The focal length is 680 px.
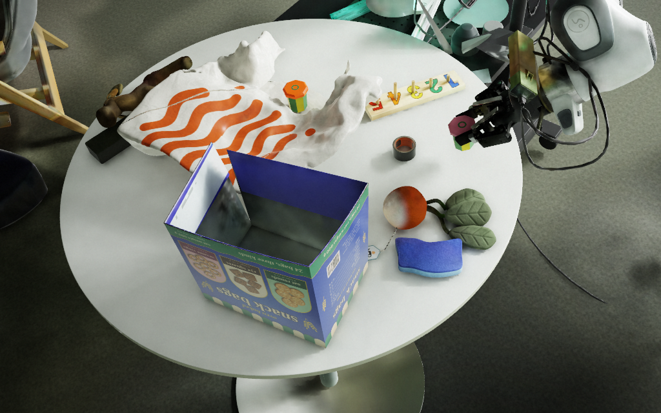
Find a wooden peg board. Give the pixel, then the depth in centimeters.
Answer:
[424, 88], 143.7 centimeters

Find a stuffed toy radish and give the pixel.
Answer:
(402, 211)

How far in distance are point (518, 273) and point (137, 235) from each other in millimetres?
1520

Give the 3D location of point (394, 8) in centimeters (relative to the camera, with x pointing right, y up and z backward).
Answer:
(15.3, 47.8, -163.2)

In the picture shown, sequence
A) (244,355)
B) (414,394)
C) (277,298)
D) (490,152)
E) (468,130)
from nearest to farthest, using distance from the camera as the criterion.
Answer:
(277,298) → (244,355) → (468,130) → (490,152) → (414,394)

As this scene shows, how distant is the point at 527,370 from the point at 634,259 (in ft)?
1.94

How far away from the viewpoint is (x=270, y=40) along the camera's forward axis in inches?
60.17

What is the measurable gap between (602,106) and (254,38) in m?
0.85

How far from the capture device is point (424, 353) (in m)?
2.23

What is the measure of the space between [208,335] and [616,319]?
161.0cm

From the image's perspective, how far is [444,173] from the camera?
130.5 cm

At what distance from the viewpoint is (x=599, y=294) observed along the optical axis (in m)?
2.31

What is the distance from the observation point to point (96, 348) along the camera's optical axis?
234.2 cm

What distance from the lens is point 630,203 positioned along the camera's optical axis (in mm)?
2525

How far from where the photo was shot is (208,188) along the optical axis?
1.09m

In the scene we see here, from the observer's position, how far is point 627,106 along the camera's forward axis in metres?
2.83

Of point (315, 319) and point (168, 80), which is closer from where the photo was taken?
point (315, 319)

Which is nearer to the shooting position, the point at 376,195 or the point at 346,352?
the point at 346,352

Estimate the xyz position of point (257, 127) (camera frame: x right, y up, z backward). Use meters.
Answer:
(-0.146, 0.159, -1.364)
